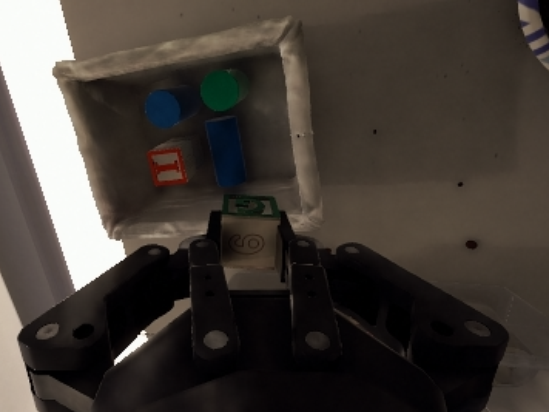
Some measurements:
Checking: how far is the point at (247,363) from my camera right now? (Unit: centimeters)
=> ~8.3 cm
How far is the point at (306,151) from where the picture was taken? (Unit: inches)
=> ~8.9 in
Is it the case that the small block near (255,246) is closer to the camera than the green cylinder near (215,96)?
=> yes
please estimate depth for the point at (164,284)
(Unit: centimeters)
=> ~12.8 cm
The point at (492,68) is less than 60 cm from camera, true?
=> yes
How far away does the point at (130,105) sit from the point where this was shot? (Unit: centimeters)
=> ~28.4 cm
